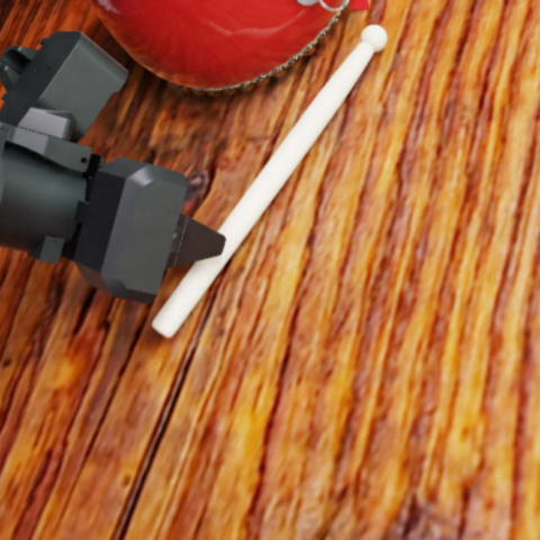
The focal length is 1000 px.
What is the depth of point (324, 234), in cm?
55.8
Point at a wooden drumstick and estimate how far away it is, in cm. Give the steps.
Pixel: (240, 218)
Opposite edges: (158, 332), (382, 27)
Apparent span = √((382 - 158)² + (332 - 27)²) = 378 px
True span ≈ 22.4 cm
Distance from the camera = focal length × true span / apparent span = 1000 × 22.4 / 378 = 59.3 cm
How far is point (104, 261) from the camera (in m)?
0.443
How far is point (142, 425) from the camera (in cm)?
55.0
